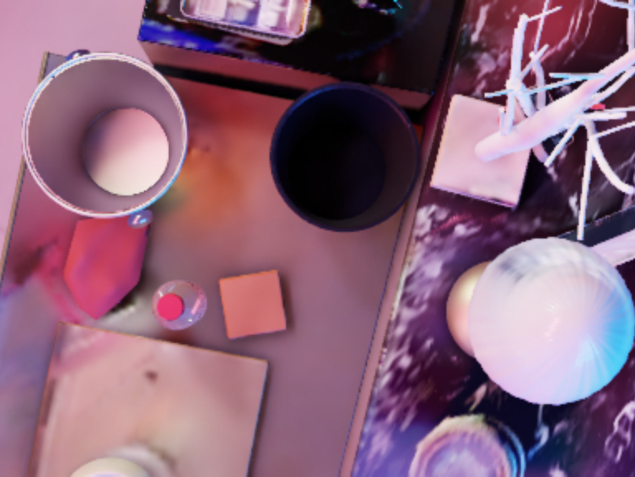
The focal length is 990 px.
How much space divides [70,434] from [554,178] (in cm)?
69.9

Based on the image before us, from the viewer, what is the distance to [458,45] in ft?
3.590

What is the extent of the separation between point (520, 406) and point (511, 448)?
4.6 cm

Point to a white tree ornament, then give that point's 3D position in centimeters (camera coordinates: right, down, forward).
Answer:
[491,158], at (18.1, -8.3, 103.2)

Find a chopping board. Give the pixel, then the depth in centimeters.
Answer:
(136,391), 129.8 centimeters

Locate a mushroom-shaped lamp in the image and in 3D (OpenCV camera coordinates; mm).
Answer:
(531, 305), at (171, 53, 793)

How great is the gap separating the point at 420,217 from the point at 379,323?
0.865 ft

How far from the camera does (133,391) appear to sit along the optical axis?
1.298m

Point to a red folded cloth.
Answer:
[98,259]

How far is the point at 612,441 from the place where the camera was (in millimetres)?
1085

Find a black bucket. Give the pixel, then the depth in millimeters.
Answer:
[364, 143], 1330 millimeters

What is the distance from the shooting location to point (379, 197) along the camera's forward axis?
131.7 centimetres

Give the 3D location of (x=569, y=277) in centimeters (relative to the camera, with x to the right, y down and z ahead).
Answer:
(20.2, 3.1, 79.6)

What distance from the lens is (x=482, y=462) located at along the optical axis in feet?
3.539

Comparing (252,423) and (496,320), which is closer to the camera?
(496,320)

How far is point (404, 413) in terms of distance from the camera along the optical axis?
107.7 centimetres

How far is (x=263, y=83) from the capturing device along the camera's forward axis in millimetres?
1302

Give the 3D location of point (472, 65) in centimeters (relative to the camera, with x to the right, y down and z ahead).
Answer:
(17.1, -19.1, 109.4)

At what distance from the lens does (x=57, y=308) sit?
1.310 m

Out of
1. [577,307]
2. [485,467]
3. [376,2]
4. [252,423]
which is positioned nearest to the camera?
[577,307]

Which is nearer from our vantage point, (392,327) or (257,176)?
(392,327)

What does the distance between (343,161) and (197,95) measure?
215 millimetres

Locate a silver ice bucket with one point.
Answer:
[85, 123]
